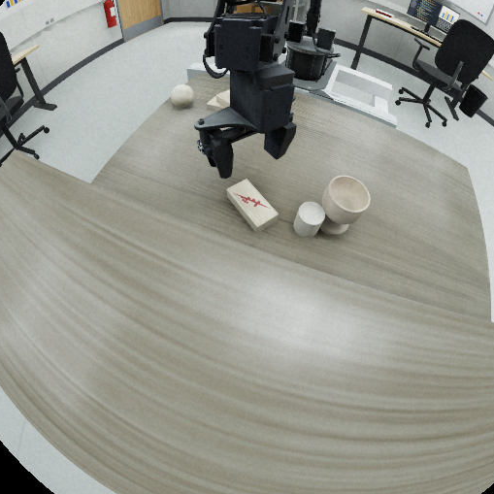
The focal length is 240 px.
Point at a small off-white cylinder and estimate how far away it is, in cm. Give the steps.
Pixel: (309, 210)
Edge pixels: (300, 235), (317, 202)
Size in pixels = √((317 - 300)² + (235 - 202)²) = 37 px
Physical size ≈ 4.1 cm
Depth = focal length × physical size / size in pixels = 240 × 4.1 / 37 = 26.6 cm
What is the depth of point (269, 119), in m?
0.160
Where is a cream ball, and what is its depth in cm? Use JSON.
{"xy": [184, 91], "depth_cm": 34.0}
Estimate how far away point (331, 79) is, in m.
0.496
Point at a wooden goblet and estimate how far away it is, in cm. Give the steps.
Pixel: (345, 192)
Edge pixels: (324, 232), (358, 180)
Size in pixels = √((358 - 324)² + (232 - 180)²) = 62 px
Physical size ≈ 7.0 cm
Depth = focal length × physical size / size in pixels = 240 × 7.0 / 62 = 27.1 cm
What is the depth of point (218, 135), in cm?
17.4
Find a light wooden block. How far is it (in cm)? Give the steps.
Pixel: (247, 201)
Edge pixels: (240, 213), (262, 196)
Size in pixels = √((262 - 240)² + (213 - 196)²) = 28 px
Physical size ≈ 3.2 cm
Depth = focal length × physical size / size in pixels = 240 × 3.2 / 28 = 27.4 cm
